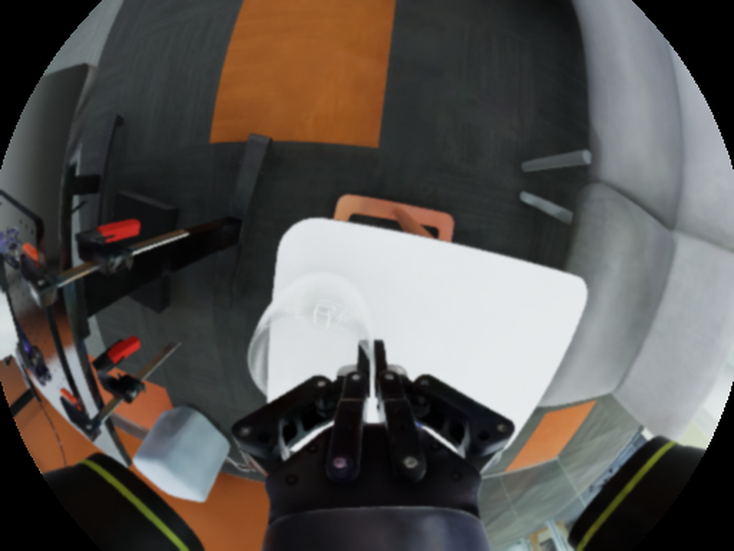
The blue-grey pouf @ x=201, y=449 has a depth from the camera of 0.953 m.
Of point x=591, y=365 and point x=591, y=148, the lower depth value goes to point x=591, y=148.
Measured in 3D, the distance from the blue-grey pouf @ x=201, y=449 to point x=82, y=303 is 1.236 m.
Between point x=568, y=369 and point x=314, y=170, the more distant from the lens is point x=314, y=170.
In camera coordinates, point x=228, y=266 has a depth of 0.798 m.
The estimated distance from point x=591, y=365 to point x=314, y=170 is 1.068 m.
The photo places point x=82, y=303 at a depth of 0.200 m.
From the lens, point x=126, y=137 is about 0.696 m away.
